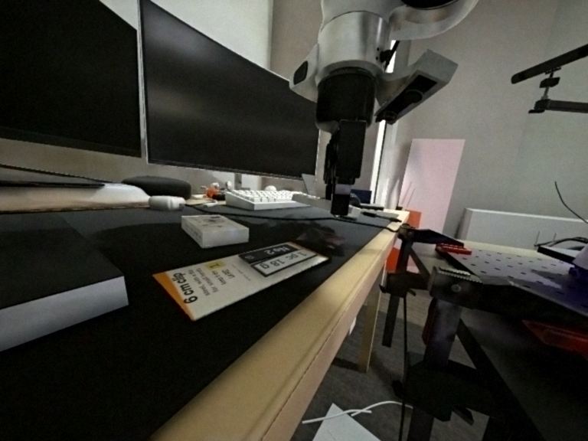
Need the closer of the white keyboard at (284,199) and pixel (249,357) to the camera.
pixel (249,357)
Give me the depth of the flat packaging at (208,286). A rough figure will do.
0.12 meters
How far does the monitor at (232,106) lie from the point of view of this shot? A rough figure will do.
0.70 meters
